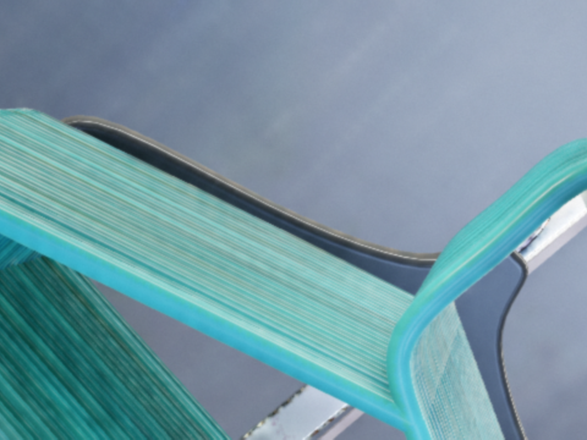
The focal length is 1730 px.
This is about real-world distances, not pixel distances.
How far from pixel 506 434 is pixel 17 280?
1.031 feet

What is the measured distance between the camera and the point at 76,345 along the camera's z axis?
717mm

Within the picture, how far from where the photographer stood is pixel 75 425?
2.119 feet

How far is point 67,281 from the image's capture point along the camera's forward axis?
2.531ft

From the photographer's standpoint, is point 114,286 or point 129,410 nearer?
point 114,286

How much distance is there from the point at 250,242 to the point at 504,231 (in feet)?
0.660

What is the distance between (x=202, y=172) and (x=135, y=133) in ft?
0.124

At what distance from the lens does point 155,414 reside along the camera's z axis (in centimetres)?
73.3

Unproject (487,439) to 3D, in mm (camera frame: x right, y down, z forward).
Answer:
(79, 90, 706)

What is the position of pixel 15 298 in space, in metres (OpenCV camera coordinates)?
(-0.112, 0.032, 0.700)

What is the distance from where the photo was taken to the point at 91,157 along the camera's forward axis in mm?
738

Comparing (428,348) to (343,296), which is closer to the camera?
(428,348)

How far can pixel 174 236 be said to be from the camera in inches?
25.35

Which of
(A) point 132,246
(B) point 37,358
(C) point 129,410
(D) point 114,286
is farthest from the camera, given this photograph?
(C) point 129,410

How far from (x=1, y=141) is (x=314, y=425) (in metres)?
0.361

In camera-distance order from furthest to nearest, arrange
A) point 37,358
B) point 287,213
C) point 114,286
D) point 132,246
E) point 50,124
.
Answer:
point 287,213 → point 50,124 → point 37,358 → point 132,246 → point 114,286

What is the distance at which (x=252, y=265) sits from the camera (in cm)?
66.0

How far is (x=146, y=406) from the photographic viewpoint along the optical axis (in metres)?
0.732

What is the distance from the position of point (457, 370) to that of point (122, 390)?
142 millimetres

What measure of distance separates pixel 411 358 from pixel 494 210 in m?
0.166

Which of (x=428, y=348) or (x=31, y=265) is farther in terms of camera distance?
(x=31, y=265)

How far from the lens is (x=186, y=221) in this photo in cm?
68.9

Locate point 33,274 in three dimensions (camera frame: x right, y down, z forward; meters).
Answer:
(-0.111, 0.023, 0.743)
